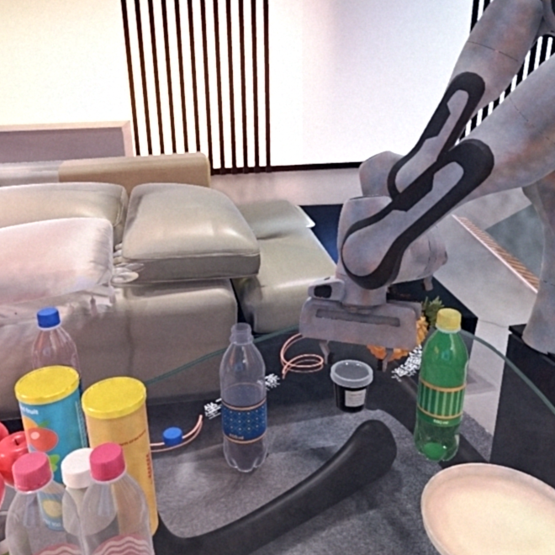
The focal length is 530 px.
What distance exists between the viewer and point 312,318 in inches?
36.45

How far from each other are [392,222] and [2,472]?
618 mm

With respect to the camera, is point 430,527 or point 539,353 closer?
point 430,527

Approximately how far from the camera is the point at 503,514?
700mm

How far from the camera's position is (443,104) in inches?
37.21

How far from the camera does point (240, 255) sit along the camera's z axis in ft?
4.679

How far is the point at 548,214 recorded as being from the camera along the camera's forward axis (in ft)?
3.397

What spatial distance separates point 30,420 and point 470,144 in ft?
2.050

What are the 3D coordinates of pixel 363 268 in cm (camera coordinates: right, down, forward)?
(12.0, -1.3, 74.2)

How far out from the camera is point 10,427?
147.4 centimetres

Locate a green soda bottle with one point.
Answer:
(449, 368)

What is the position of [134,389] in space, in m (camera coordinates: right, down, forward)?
(-0.168, 0.131, 0.621)

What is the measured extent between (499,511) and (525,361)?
1.669 ft

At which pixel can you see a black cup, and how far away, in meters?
[351, 398], 0.893 meters

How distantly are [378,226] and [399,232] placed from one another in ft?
0.105

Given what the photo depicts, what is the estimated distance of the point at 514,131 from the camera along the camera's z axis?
0.641m

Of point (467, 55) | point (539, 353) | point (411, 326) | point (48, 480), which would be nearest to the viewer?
point (48, 480)

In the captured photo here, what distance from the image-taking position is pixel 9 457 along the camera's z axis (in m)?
0.707

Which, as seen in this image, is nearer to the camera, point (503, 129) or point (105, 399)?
point (105, 399)

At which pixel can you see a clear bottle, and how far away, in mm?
[107,503], 480 mm
